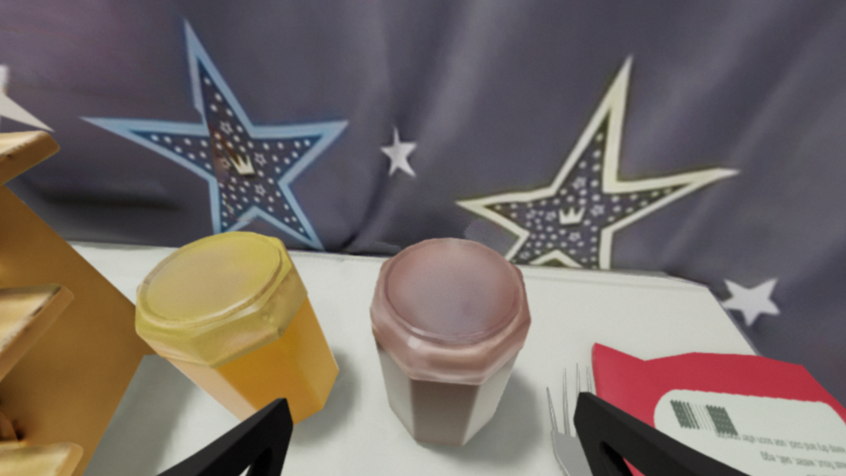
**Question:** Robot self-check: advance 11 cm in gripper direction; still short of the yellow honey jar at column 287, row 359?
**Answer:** no

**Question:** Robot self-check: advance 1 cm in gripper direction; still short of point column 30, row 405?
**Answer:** yes

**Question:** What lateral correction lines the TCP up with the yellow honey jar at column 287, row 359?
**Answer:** left 7 cm

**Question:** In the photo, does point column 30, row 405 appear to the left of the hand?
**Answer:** yes

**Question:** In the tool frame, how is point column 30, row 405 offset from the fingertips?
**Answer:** left 19 cm, down 3 cm, forward 3 cm

